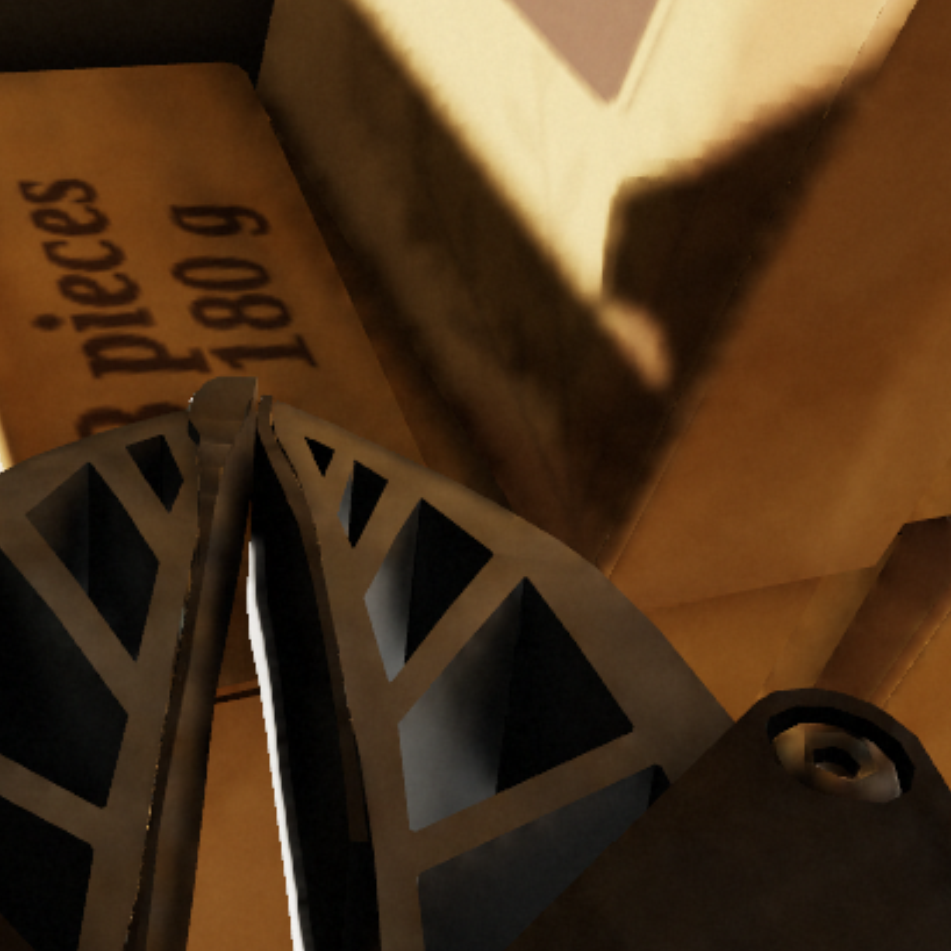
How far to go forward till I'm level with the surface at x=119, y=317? 3.3 cm
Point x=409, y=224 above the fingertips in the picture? Yes
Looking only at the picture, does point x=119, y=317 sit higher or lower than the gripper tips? Higher
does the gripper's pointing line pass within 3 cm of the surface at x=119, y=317 Yes
